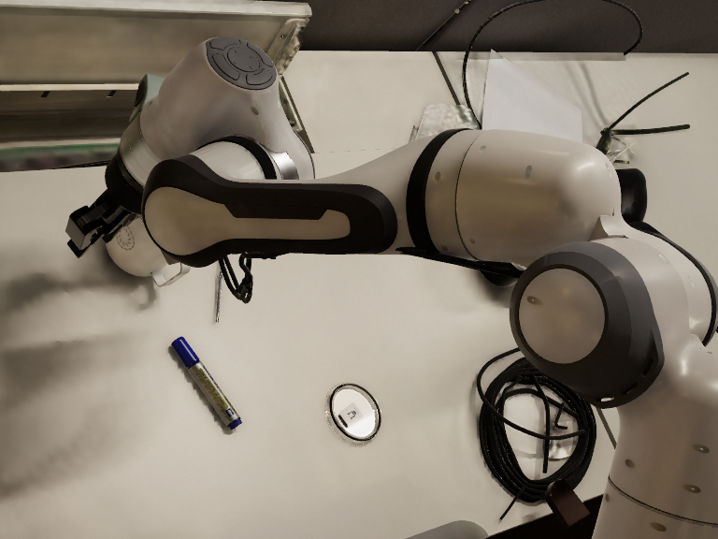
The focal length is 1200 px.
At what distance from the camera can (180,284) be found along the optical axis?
58.95 inches

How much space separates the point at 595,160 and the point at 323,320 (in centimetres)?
72.7

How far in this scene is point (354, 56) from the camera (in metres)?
1.898

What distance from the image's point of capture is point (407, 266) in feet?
5.722

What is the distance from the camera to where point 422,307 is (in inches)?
67.79

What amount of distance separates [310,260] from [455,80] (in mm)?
539

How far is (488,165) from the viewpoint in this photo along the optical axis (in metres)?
0.949

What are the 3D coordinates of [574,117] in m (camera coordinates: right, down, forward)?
(0.388, -0.273, 2.160)

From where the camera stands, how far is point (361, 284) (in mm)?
1674

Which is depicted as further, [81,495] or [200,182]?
[81,495]

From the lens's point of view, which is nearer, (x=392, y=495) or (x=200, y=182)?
(x=200, y=182)

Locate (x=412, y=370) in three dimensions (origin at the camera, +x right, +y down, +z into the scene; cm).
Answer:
(7.4, 13.9, 165.4)

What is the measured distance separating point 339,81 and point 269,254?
0.821m

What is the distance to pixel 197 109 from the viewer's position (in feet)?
3.643

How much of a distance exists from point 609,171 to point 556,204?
2.17 inches

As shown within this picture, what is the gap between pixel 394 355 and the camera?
5.408 ft

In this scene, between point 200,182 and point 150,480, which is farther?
point 150,480
